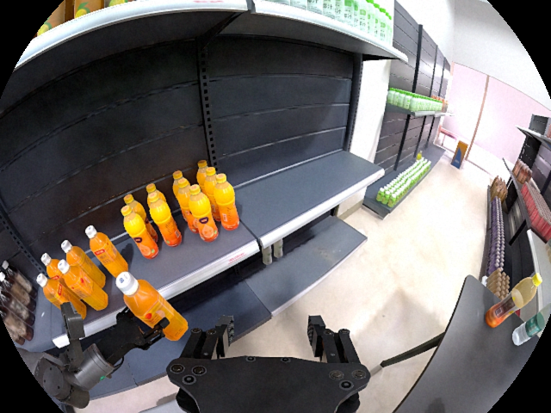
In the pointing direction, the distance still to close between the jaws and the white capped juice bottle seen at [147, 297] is 13 cm.
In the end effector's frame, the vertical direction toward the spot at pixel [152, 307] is down.
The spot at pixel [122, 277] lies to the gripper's left.
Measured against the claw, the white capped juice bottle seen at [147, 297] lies left.
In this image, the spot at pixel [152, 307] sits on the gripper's left.
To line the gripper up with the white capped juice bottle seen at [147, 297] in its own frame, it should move 20 cm to the left and 5 cm down.
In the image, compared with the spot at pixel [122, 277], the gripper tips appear lower.
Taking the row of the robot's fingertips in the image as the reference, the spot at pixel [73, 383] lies below it.
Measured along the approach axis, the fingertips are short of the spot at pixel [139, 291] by 12 cm.
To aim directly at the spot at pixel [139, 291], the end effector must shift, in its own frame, down.
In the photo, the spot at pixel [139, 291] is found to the left of the gripper.
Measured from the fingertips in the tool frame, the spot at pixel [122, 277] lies 23 cm to the left, 2 cm down and 11 cm forward.
